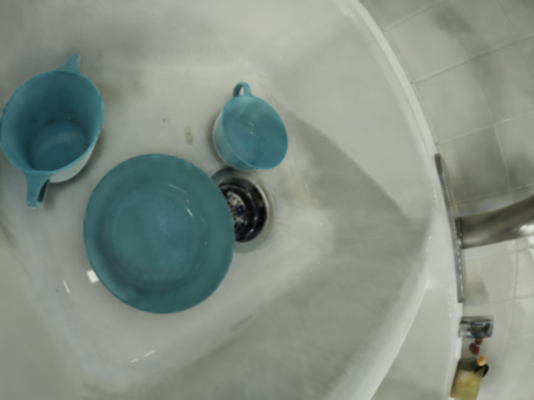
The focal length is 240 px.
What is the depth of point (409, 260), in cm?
24.9
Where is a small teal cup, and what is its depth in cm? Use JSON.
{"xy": [239, 136], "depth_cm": 32.0}
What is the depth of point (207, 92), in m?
0.303
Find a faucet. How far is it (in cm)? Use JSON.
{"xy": [516, 219], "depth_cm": 18.2}
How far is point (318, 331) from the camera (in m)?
0.194
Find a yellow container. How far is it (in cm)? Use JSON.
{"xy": [462, 377], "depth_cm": 26.9}
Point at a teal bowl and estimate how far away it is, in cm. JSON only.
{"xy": [160, 244], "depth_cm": 22.6}
